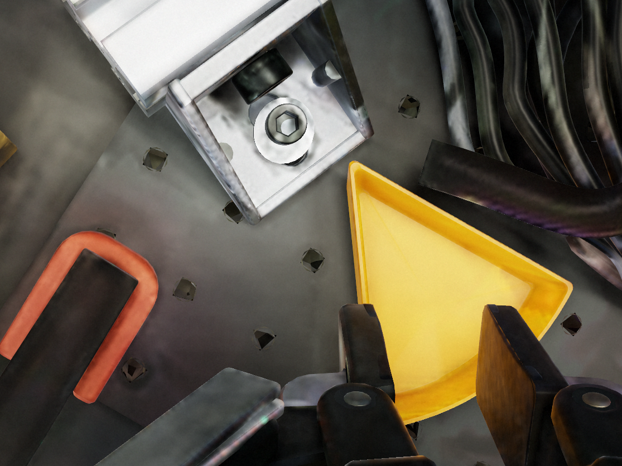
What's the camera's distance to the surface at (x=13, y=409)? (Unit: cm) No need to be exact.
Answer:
18
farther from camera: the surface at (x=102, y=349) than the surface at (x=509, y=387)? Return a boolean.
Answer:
True
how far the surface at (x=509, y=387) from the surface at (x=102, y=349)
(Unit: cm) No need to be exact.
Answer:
11
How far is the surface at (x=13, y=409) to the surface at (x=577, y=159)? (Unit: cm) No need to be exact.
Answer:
15
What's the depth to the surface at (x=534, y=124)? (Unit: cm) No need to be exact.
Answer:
21
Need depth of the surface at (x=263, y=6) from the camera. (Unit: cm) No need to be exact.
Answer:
18
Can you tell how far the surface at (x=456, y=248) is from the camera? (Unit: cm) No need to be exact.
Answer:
22
